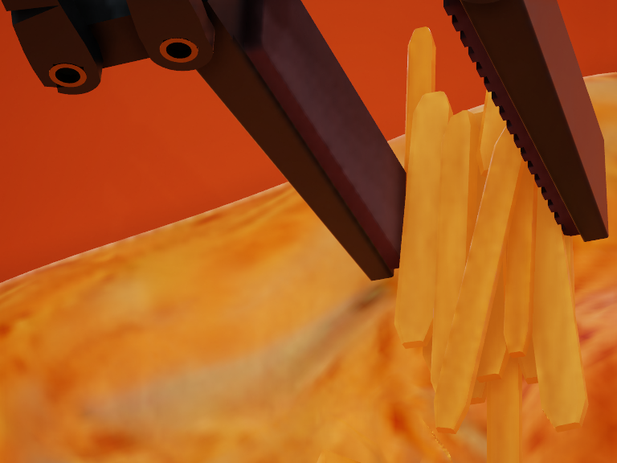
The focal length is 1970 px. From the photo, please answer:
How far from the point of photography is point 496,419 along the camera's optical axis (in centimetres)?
34.1

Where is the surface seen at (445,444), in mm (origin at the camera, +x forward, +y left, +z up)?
(446, -31, -48)

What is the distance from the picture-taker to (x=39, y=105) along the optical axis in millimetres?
494

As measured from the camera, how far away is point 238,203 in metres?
0.52

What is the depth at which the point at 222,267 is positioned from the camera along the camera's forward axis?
0.50 m

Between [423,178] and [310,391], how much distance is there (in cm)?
10.8

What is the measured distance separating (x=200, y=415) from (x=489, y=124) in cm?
13.6

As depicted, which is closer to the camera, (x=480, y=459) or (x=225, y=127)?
(x=480, y=459)

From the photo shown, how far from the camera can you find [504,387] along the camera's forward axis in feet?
1.13

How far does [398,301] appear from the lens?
0.36m

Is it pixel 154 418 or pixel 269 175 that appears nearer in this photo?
pixel 154 418

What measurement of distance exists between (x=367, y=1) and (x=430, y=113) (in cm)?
14.4

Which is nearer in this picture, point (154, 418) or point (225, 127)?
point (154, 418)

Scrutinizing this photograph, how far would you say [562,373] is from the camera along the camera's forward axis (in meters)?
0.34

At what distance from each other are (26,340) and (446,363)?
0.555 feet

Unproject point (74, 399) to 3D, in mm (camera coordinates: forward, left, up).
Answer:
(471, 56, -40)

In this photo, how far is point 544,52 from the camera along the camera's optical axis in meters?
0.31
